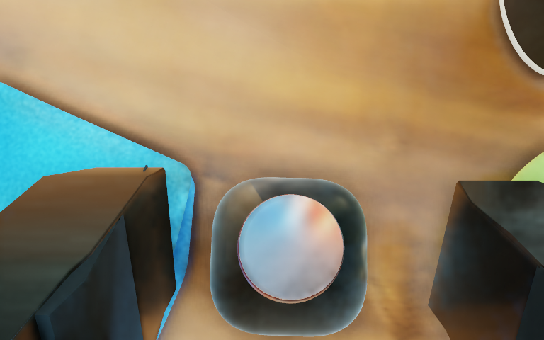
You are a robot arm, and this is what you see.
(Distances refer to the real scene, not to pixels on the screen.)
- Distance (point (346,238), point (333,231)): 1.4 cm.
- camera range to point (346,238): 8.3 cm.
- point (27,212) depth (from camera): 6.1 cm.
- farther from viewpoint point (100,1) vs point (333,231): Point (100,1).
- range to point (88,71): 12.5 cm.
